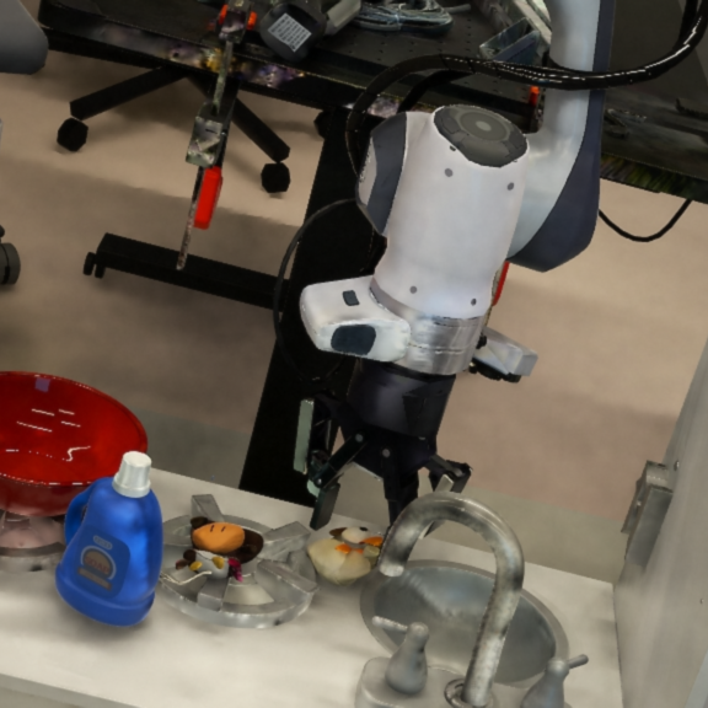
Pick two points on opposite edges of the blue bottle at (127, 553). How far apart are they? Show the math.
Actual span ≈ 6.9 cm
Edges: (66, 542), (162, 560)
Apparent span = √((162 − 66)² + (560 − 542)²) = 98 px
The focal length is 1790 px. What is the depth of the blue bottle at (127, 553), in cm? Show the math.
Distance = focal length × actual span / apparent span = 1790 × 6.9 / 98 = 126.0 cm
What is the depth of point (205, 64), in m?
1.464
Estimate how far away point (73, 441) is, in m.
1.381
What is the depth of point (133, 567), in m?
1.224
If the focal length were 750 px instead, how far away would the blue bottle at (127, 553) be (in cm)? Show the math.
Distance = focal length × actual span / apparent span = 750 × 6.9 / 98 = 52.8 cm
